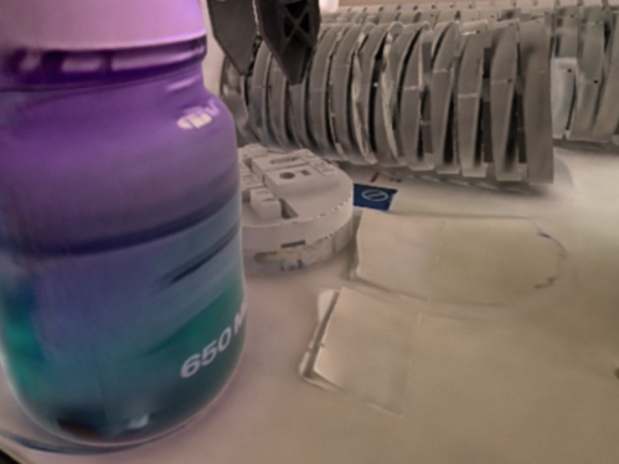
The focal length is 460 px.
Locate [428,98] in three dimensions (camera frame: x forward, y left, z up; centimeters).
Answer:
(30.3, -7.2, 8.8)

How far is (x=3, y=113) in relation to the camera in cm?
9.8

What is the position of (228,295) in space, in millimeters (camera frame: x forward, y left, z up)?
(149, 28, -20)

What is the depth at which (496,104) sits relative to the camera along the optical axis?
28.3 centimetres

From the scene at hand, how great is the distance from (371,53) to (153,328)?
244 mm

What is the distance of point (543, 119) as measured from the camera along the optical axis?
278 millimetres

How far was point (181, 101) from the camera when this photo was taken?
0.12m

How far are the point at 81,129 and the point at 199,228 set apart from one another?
0.134 ft

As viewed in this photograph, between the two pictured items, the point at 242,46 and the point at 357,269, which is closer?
the point at 357,269

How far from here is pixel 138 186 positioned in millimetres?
106

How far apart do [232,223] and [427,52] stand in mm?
227

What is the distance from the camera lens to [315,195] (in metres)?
0.25

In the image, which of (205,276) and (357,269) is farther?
(357,269)

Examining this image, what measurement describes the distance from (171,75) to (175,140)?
0.059 feet

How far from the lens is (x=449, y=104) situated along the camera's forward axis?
0.29 meters

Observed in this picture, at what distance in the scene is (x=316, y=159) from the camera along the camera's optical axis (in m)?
0.28

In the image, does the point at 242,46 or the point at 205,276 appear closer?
the point at 205,276
